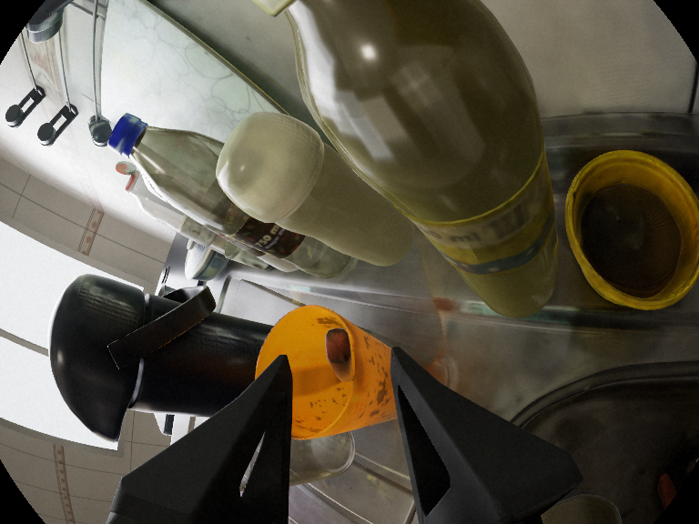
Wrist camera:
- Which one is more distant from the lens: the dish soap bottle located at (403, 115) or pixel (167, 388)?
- pixel (167, 388)
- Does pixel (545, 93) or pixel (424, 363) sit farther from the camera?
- pixel (424, 363)
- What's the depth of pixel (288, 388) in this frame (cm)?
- about 9.5 cm
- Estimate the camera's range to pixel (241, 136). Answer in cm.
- about 14.1 cm
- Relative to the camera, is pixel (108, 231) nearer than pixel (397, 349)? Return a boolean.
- false
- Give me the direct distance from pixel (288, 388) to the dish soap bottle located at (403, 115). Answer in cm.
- about 9.5 cm
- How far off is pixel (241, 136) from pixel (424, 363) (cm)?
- about 21.8 cm
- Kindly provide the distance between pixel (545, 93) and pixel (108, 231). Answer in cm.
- about 204.4 cm
